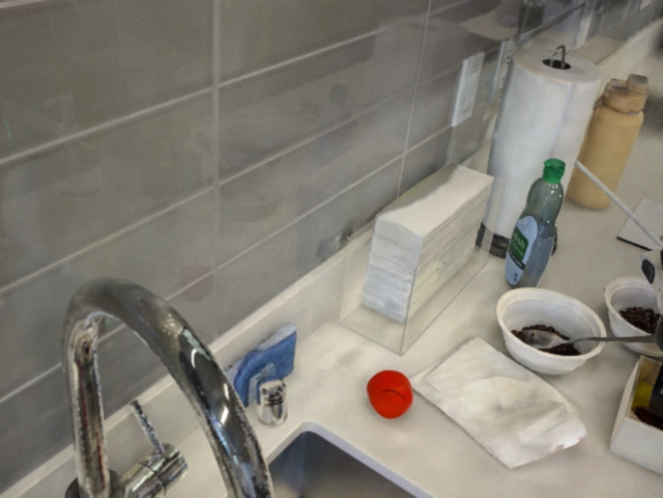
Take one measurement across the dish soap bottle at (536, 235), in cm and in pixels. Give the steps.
Actual size ~ 6.9 cm
Opposite edges: (512, 230), (554, 240)
Size in the image = sqrt((554 - 512)**2 + (240 - 230)**2) = 43 px
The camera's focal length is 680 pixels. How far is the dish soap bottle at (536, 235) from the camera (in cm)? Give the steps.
Depth = focal length * actual size / size in the image = 680 * 6.9 / 43 = 109.1 cm
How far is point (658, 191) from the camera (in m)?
1.460
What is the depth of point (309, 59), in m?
0.723
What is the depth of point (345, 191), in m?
0.910
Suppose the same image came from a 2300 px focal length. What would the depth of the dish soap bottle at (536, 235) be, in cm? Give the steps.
Depth = focal length * actual size / size in the image = 2300 * 6.9 / 43 = 369.1 cm
